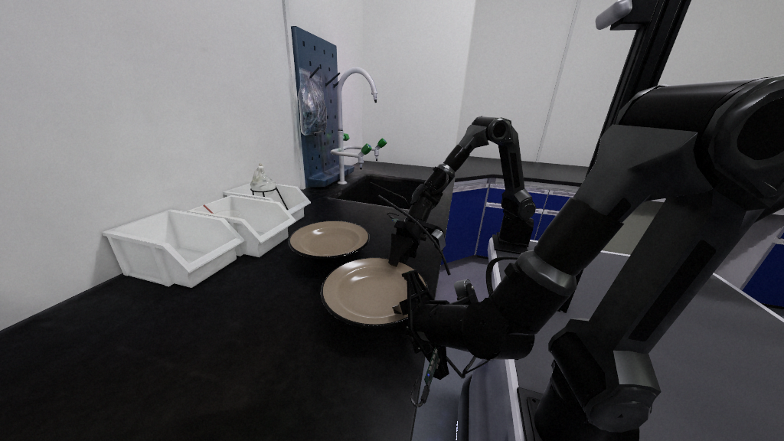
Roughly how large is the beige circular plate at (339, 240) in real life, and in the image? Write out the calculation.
Actual size ≈ 22.0 cm
Opposite edges: (288, 241), (368, 241)
Size in pixels = 368 - 288 = 80 px
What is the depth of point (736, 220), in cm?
20.6
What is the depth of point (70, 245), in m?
0.55
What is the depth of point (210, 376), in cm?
41.9
